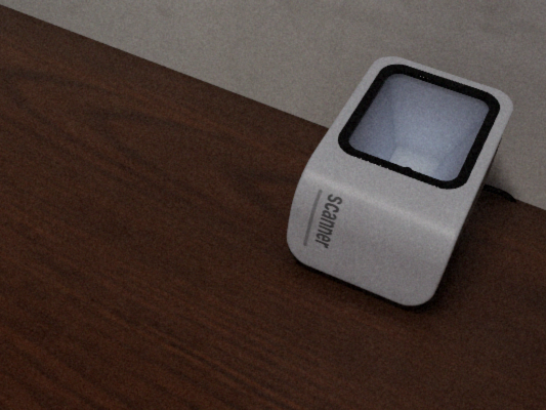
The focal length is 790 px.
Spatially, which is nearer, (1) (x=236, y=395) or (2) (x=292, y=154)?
(1) (x=236, y=395)

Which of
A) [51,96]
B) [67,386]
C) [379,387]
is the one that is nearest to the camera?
[67,386]

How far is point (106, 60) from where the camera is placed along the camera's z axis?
0.63 metres

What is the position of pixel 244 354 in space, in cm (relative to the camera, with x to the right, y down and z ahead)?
(-1.4, 7.1, 37.8)

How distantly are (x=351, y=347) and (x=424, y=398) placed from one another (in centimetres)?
4.4

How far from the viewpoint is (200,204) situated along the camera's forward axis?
1.578 ft

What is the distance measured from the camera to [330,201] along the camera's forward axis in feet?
1.37

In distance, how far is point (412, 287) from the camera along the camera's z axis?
0.41 m

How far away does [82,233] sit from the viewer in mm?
436

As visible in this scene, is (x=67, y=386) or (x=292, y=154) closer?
(x=67, y=386)

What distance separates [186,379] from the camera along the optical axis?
358 millimetres

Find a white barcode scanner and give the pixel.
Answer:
(377,224)

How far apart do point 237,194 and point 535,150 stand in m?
0.21

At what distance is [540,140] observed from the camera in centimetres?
53.2

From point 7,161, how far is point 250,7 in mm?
215

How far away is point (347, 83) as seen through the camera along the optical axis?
57.7 cm

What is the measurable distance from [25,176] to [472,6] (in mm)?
305

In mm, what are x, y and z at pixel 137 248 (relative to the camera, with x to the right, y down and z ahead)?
(-74, 24, 433)
